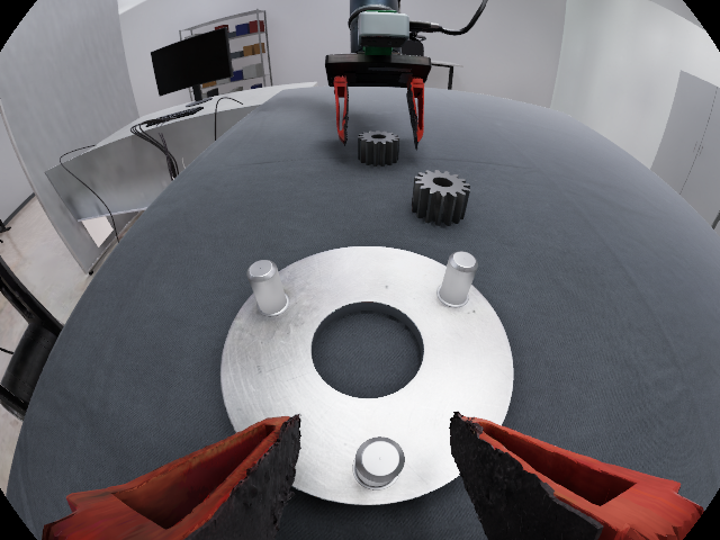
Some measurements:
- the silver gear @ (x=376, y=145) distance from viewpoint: 0.26 m
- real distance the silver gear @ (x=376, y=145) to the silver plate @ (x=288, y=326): 0.20 m
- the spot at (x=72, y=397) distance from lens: 0.10 m
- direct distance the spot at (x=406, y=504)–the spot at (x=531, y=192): 0.28 m
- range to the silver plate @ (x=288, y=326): 0.13 m
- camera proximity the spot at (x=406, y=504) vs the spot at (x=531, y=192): the spot at (x=406, y=504)
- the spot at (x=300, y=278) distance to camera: 0.16 m
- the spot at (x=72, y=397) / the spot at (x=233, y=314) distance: 0.12 m
